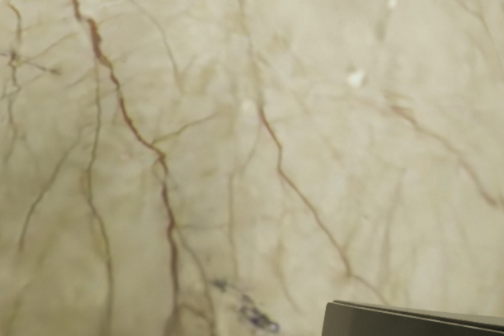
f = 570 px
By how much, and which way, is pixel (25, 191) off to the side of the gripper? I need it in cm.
Lining my fingers up with pixel (25, 191) takes a sideways move of 6.2 centimetres to the left.
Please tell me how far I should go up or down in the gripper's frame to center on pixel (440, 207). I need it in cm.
The gripper's vertical error to pixel (440, 207), expressed in its own frame, is 3.9 centimetres down.
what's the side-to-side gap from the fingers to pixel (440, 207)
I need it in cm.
Laterally, pixel (440, 207) lies away from the gripper tips by 10.6 centimetres to the right.
